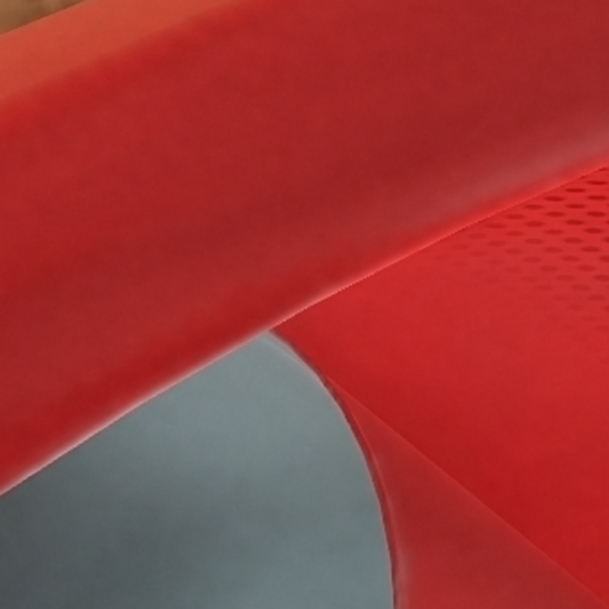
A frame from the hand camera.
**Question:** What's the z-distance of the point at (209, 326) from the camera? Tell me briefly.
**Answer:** Roughly 5.5 centimeters.

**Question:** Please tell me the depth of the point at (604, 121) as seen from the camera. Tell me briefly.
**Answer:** 6.7 centimeters from the camera.

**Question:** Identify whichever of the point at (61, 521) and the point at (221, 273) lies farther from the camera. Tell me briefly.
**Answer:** The point at (61, 521) is further.

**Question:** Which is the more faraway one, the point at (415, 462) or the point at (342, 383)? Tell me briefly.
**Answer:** The point at (342, 383) is the more distant one.

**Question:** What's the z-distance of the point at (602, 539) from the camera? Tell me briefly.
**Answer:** Its depth is about 29.0 centimeters.

